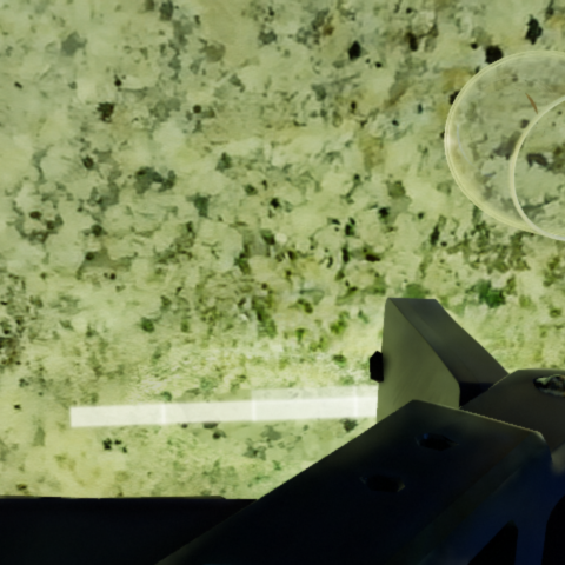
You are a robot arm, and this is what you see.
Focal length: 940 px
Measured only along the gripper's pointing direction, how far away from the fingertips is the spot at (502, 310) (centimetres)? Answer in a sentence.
Counting only the direction the gripper points, the spot at (502, 310) is ahead of the jaw tips by 35.9 cm.
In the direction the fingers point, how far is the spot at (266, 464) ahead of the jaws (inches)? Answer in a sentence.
The remaining forward travel before the fingers are even with the spot at (266, 464) is 14.5 in.
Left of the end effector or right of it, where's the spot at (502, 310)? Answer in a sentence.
With respect to the fingers, the spot at (502, 310) is located on the right.
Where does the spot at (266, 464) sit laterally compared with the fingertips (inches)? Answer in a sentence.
The left/right displacement of the spot at (266, 464) relative to the tool tip is 3.1 in to the right.
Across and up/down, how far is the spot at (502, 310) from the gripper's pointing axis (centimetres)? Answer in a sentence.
In the tool frame, pointing the fingers straight at the spot at (502, 310) calls for a shift of 20.6 cm to the right and 10.4 cm down.
